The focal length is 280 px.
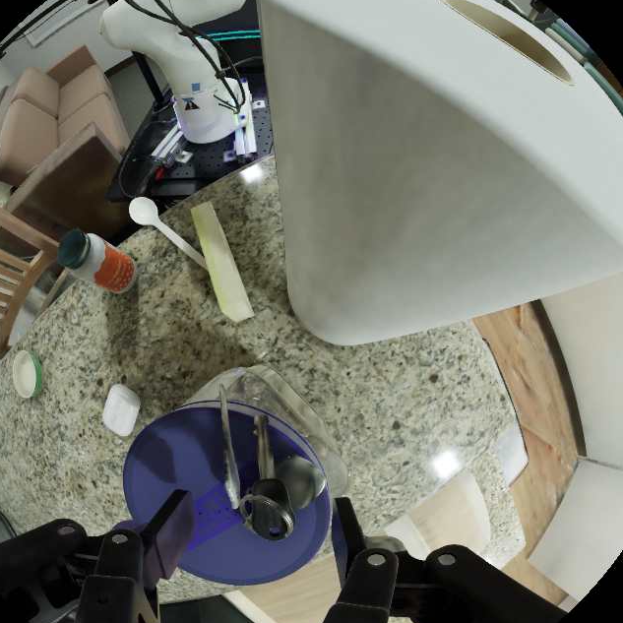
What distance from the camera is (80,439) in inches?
10.06

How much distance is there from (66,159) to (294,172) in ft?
3.96

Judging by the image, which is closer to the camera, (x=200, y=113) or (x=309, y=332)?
(x=309, y=332)

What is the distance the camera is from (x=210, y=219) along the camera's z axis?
9.55 inches

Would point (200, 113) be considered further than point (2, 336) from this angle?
No

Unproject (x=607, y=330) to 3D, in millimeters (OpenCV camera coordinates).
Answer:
(1537, 78, 845)

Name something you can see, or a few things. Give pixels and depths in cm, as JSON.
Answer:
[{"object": "small white case", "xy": [128, 408], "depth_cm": 25.0}, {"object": "white spoon", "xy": [144, 206], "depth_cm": 31.3}, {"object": "wooden chair", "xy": [17, 298], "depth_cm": 51.9}, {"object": "white paper towel roll", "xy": [444, 111], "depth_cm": 2.5}, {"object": "yellow sponge", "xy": [208, 234], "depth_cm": 24.0}, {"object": "keys", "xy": [280, 501], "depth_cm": 10.0}]

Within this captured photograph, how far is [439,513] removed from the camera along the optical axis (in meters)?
0.34

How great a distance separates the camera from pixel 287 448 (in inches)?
4.50

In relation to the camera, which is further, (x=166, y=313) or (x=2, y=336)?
(x=2, y=336)

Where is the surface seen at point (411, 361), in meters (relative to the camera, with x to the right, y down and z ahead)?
(0.114, 0.056, 0.298)

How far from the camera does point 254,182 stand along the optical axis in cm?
32.6

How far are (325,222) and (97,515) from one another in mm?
472

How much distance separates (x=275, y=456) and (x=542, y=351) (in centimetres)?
191.8

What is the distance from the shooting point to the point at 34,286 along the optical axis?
905 millimetres

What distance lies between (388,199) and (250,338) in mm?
263

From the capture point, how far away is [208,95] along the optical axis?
41.1 cm

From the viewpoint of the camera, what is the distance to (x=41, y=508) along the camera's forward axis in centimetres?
22.0
